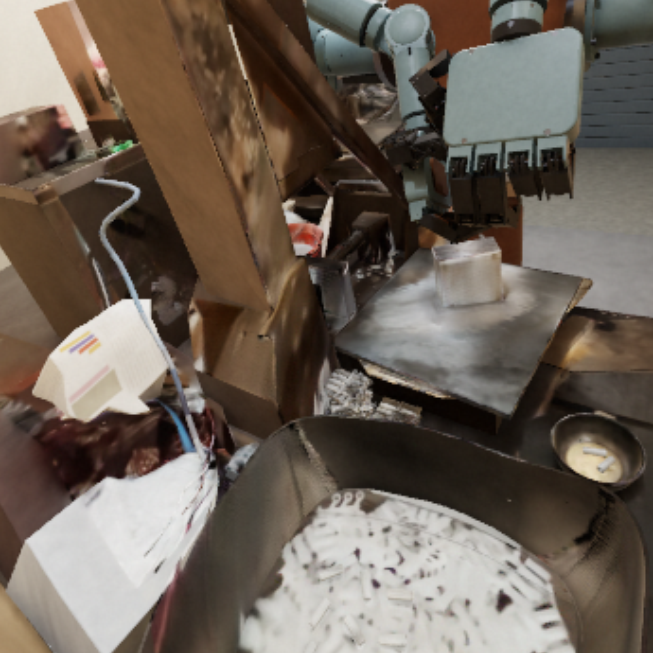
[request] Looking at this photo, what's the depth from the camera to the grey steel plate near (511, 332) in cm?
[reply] Roughly 67.2 centimeters.
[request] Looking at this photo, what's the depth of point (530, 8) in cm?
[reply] Roughly 34.6 centimeters.
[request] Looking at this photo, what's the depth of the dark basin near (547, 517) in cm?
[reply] Roughly 47.9 centimeters.
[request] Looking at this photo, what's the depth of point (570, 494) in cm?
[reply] Roughly 43.9 centimeters.
